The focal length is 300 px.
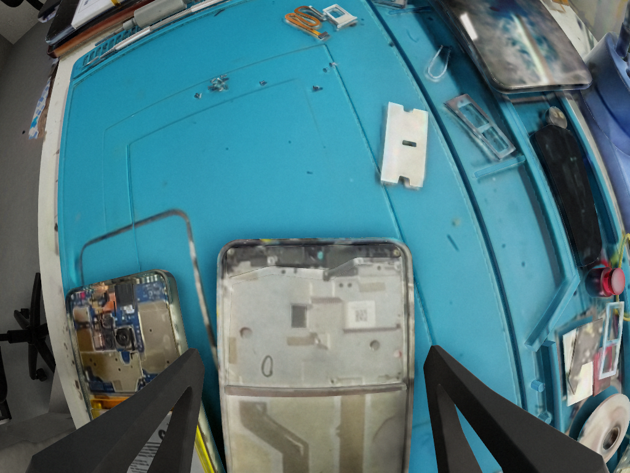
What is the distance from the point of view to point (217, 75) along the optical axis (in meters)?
0.15

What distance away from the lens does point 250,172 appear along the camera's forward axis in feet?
0.44

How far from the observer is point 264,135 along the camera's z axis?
136 mm

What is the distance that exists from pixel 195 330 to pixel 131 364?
37 millimetres

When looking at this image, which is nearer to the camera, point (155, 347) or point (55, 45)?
point (155, 347)

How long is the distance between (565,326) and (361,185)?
0.12 metres

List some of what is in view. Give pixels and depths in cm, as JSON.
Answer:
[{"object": "razor blade", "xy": [415, 129], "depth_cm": 12.7}, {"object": "grey flat sheet", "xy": [592, 332], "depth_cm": 9.6}, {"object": "black office chair", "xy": [27, 332], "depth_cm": 81.3}, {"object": "dark glossy phone screen", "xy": [513, 29], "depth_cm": 11.5}, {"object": "black tapered slab", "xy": [556, 153], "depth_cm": 11.3}]

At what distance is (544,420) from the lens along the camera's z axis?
9.7 centimetres

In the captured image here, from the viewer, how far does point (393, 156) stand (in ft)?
0.41

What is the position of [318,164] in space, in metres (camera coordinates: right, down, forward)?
(0.002, -0.032, 0.132)

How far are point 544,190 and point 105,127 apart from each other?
246 mm

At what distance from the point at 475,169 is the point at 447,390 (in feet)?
0.32

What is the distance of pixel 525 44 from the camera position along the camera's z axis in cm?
11.3

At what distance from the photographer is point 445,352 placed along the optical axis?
96mm

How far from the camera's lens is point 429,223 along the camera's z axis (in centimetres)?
12.4

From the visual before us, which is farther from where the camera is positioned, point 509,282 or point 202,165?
point 202,165

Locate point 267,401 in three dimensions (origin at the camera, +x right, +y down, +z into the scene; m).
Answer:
(-0.019, 0.064, 0.106)
